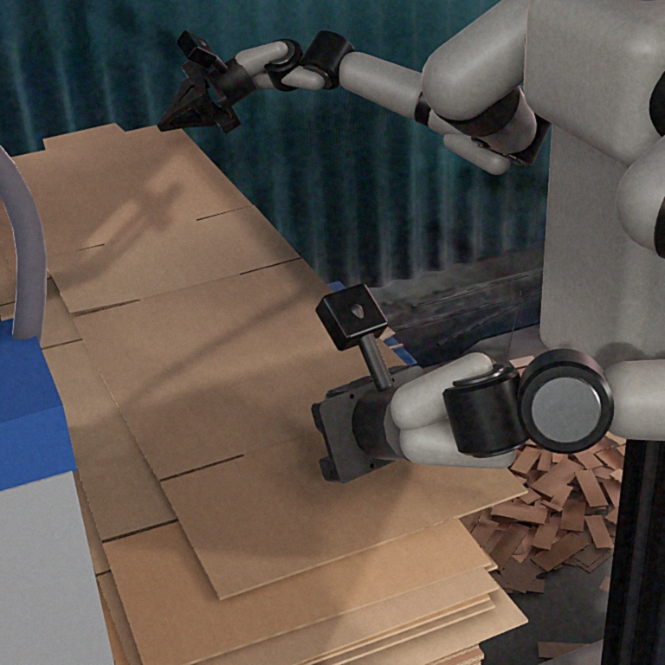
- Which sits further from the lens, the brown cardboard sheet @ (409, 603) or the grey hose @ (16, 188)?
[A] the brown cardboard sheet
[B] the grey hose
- A
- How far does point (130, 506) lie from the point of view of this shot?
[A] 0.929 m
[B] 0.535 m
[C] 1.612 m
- A
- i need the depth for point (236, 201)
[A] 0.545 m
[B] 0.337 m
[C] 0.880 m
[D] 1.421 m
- D
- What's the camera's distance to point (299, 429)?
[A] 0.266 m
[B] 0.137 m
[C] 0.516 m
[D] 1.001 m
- D
